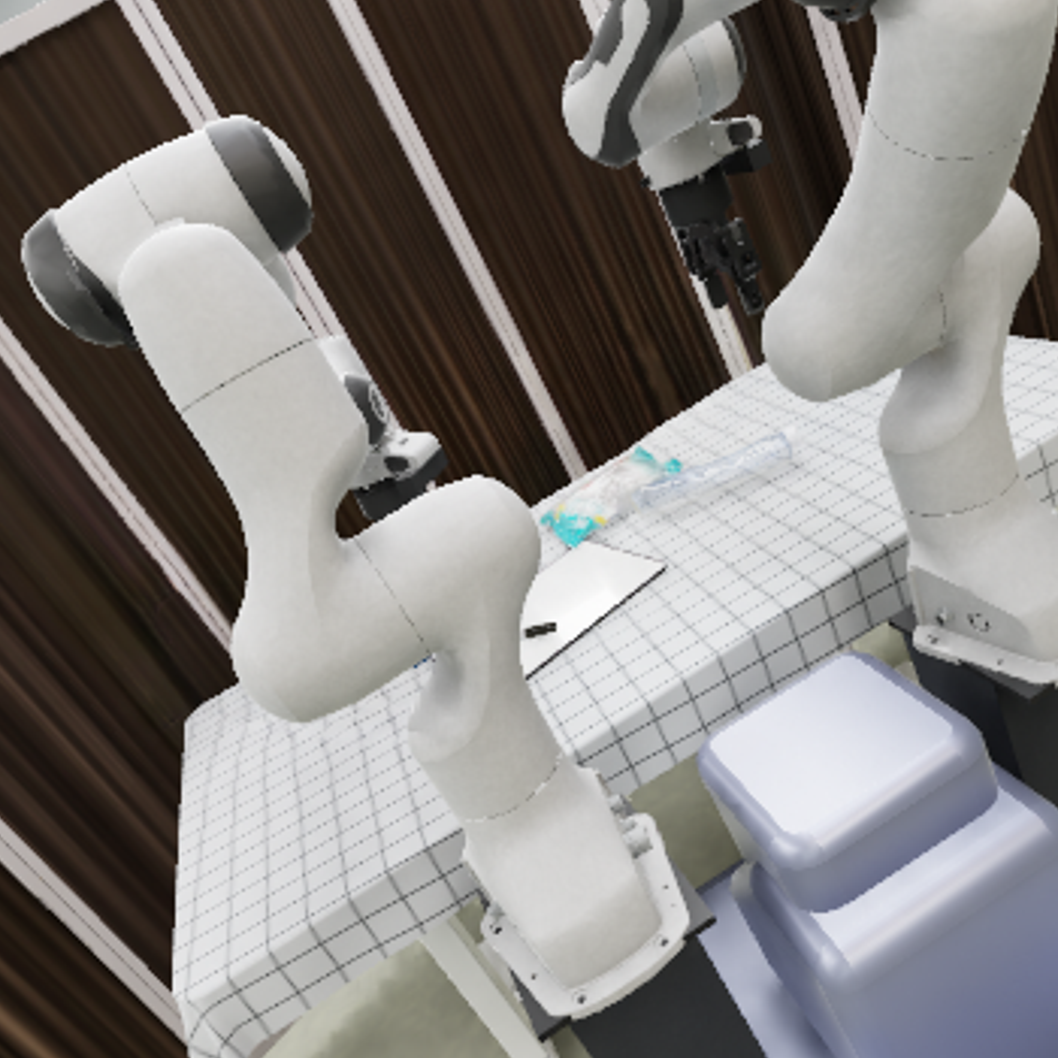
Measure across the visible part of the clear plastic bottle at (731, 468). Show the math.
Actual size ≈ 24.7 cm
Endpoints: (632, 507), (791, 445)
Size in the image = √((791 − 632)² + (507 − 445)²) = 171 px
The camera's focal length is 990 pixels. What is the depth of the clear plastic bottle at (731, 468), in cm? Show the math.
Distance = focal length × actual size ÷ size in the image = 990 × 24.7 ÷ 171 = 143.0 cm
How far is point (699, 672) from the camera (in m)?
1.126
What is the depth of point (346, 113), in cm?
177.8
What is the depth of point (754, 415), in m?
1.660
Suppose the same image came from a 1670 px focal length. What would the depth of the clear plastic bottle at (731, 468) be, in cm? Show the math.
Distance = focal length × actual size ÷ size in the image = 1670 × 24.7 ÷ 171 = 241.2 cm
